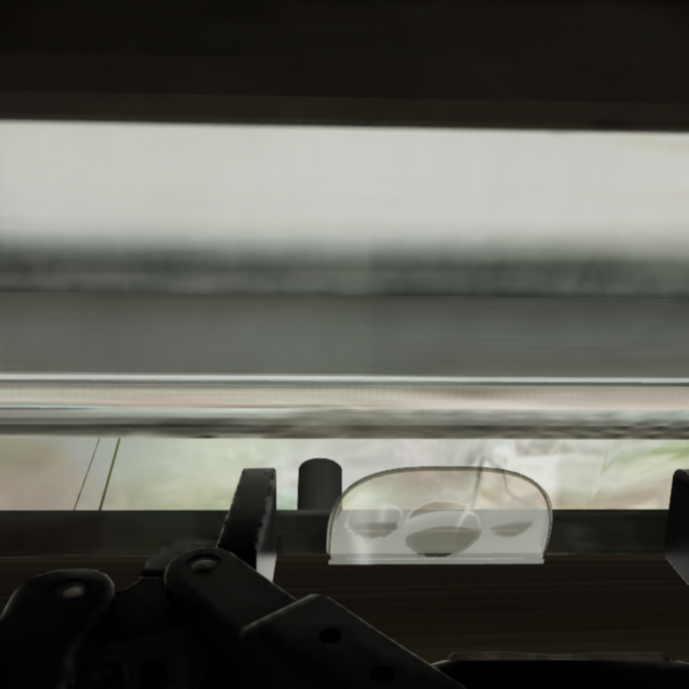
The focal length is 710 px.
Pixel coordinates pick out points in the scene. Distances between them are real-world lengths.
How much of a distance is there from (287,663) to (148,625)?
29mm

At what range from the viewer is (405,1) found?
0.82 m

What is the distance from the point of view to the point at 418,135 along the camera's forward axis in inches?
11.62

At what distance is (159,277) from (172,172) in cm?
5.6

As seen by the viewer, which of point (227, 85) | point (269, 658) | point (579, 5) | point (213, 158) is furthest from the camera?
point (579, 5)

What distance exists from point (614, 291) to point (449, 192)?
0.334ft

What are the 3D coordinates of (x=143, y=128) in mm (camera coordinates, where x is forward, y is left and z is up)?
(291, 82, 88)

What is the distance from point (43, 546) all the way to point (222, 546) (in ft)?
0.26

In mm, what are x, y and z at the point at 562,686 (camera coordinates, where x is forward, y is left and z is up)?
(88, -27, -42)

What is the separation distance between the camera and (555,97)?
1.342 feet

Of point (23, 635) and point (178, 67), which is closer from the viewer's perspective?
point (23, 635)

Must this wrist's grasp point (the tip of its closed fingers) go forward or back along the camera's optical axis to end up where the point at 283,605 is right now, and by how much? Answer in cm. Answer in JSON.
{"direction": "back", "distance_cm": 7.0}

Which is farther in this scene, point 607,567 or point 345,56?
point 345,56

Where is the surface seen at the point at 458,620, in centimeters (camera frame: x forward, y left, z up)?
(16.8, -2.7, -6.5)

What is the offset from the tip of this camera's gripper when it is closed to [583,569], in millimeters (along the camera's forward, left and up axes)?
(5, -31, -22)

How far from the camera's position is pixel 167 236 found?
32.4 cm

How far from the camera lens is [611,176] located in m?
0.31

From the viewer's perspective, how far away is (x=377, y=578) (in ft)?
0.57

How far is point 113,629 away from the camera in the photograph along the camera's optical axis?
103 millimetres

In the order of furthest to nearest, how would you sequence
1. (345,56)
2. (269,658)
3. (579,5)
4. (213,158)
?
(579,5), (345,56), (213,158), (269,658)

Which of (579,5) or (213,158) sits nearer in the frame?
(213,158)

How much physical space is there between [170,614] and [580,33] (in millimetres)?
802

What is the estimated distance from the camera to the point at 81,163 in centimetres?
30.0

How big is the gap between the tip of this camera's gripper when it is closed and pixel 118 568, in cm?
8.5

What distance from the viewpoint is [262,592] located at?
10.2cm

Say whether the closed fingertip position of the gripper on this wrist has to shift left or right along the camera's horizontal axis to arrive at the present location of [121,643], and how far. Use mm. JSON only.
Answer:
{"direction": "left", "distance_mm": 59}

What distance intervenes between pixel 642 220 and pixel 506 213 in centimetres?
6.3
